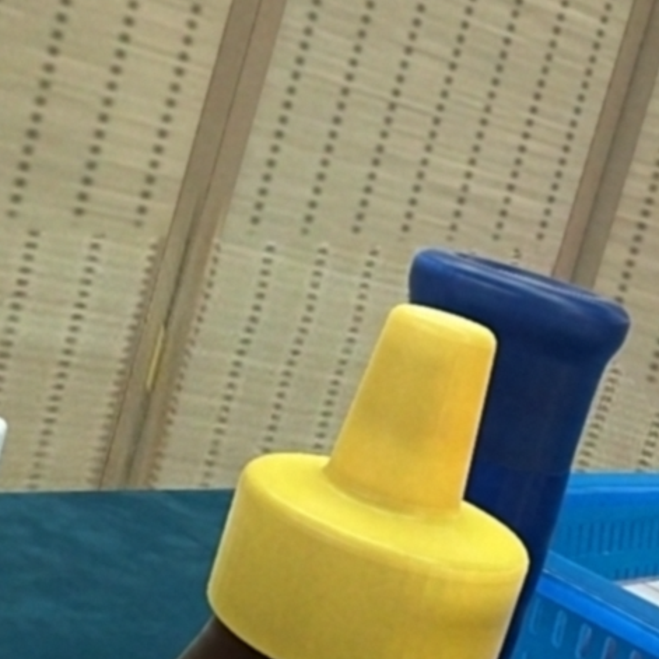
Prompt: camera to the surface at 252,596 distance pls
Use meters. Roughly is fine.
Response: 0.16 m

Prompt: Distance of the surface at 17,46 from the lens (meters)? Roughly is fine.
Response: 1.04 m

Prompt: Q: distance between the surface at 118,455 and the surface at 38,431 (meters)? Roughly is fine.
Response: 0.09 m

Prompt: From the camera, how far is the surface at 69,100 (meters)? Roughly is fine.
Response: 1.08 m

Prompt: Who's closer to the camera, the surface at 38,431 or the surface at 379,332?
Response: The surface at 38,431

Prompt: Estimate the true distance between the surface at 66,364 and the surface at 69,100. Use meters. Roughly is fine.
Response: 0.24 m

